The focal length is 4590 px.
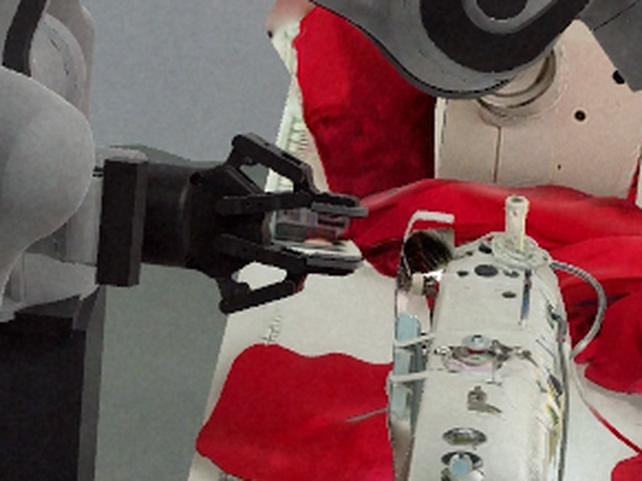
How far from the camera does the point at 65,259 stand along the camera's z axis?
3.359m

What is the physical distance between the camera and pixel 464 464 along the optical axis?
2.909 metres

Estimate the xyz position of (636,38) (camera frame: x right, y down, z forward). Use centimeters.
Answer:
(19.0, -12.2, 276.7)

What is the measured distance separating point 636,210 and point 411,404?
2.437ft

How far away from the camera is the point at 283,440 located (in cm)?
344.5

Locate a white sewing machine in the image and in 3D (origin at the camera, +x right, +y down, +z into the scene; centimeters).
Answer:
(501, 393), at (12.1, 10.2, 306.1)

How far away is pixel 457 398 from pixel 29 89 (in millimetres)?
349

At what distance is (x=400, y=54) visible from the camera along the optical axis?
9.345 feet

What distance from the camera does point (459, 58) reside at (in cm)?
274.7

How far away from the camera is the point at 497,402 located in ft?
10.001

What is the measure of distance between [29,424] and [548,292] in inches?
22.93

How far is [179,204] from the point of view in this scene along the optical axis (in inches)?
130.55

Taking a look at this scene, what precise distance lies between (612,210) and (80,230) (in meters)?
0.639

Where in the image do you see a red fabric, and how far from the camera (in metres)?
[627, 356], 3.599 metres

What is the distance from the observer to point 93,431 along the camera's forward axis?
3.777m

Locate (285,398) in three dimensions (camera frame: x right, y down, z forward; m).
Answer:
(-0.027, 0.120, 3.505)

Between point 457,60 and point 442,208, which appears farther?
point 442,208
